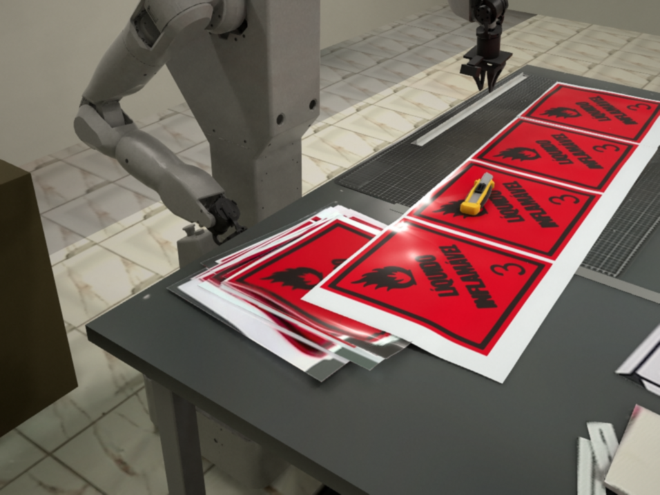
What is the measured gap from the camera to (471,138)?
1757 millimetres

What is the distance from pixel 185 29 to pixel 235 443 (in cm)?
114.8

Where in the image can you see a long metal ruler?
(463, 116)

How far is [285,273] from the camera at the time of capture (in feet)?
4.085

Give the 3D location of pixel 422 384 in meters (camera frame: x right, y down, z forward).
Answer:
(0.129, 0.190, 1.035)

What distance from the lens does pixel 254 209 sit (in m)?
1.859

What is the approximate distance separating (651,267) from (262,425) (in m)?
0.751

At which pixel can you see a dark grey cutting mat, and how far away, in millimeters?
[410, 164], 1633 millimeters

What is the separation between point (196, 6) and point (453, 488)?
1.068 metres

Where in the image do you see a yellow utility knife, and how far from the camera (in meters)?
[475,205], 1.433 meters

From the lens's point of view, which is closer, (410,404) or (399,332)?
(410,404)

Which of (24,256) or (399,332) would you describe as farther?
(24,256)

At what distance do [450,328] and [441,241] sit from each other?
0.258 meters

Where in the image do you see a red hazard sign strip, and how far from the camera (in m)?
(499, 286), 1.234 m

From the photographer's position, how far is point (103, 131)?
1.753m

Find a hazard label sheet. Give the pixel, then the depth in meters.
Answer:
(611, 107), 1.927 meters

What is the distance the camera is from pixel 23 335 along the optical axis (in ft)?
7.578

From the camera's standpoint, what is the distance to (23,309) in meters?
2.277

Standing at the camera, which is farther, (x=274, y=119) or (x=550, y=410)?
(x=274, y=119)

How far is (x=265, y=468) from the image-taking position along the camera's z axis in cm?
211.4

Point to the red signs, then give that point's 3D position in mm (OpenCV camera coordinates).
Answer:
(331,243), at (3, -8, 1338)

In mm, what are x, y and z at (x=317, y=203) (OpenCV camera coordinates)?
(-25, -86, 1477)

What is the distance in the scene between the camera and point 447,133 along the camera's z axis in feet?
5.845
